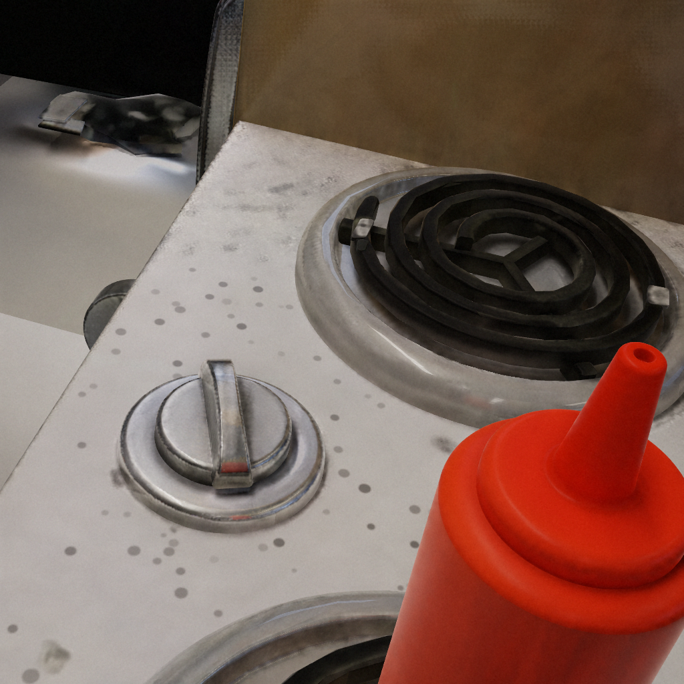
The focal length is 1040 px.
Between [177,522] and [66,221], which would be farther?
[66,221]

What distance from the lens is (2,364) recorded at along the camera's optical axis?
1.101m

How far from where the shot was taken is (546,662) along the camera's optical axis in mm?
120

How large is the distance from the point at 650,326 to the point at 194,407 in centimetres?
14.1

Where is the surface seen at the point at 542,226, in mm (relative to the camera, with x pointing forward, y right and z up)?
(351, 68, 39)

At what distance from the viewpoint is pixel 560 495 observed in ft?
0.397

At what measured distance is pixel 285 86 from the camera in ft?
1.319

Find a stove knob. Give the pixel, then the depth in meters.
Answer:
(242, 420), 0.255 meters

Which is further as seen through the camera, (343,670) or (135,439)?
(135,439)

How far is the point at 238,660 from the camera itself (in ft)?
0.695

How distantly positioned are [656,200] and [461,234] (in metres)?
0.105

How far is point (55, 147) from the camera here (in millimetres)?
1457

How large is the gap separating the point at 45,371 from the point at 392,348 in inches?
34.24

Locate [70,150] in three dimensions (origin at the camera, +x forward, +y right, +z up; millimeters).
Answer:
(1457, -381, 269)

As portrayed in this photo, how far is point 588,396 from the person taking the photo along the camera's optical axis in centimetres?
29.4

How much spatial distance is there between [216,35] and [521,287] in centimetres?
19.5

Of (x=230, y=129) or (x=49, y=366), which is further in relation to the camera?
(x=49, y=366)

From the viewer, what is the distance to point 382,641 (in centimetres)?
21.1
